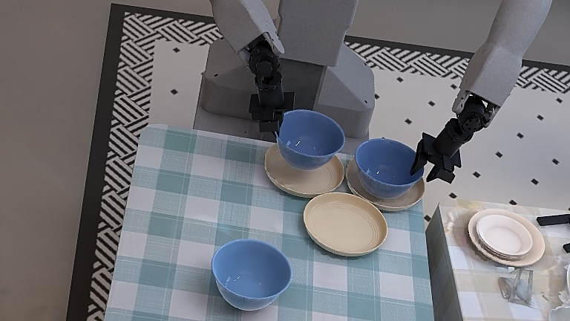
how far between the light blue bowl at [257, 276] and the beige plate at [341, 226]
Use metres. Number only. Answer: 0.28
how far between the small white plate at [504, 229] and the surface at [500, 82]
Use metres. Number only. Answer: 0.46
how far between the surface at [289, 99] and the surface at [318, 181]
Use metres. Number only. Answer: 0.24
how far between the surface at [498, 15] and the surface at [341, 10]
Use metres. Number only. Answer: 0.39
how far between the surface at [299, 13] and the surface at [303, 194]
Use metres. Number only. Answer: 0.44
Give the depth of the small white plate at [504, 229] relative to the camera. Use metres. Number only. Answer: 2.75
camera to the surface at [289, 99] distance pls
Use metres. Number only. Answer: 2.51
